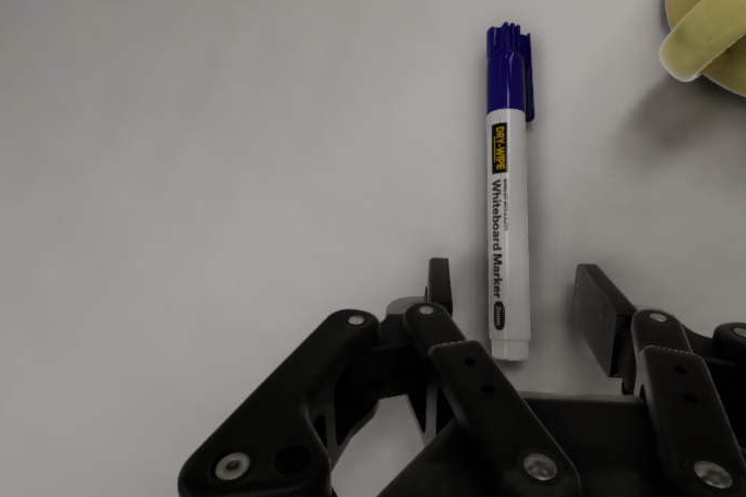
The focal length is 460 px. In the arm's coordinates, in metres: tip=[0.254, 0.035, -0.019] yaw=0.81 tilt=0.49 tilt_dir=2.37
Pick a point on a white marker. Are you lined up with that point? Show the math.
White marker: pixel (509, 146)
Where the gripper would land: (505, 282)
Gap right in the image ≈ 0.001 m
Gap up in the image ≈ 0.050 m
Image right, in the arm's axes = (cos(yaw), sin(yaw)) = (cos(0.81), sin(0.81)) = (0.689, 0.724)
Image up, in the arm's axes = (-sin(yaw), cos(yaw)) = (-0.724, 0.689)
Move = gap right × image right + gap up × image up = 0.001 × (0.689, 0.724) + 0.050 × (-0.724, 0.689) = (-0.036, 0.035) m
Goal = tip + move = (0.254, 0.035) + (-0.036, 0.035) = (0.218, 0.070) m
Length of the move = √((-0.036)² + 0.035²) = 0.050 m
Lined up (within 0.02 m)? 0.050 ≥ 0.02, so no
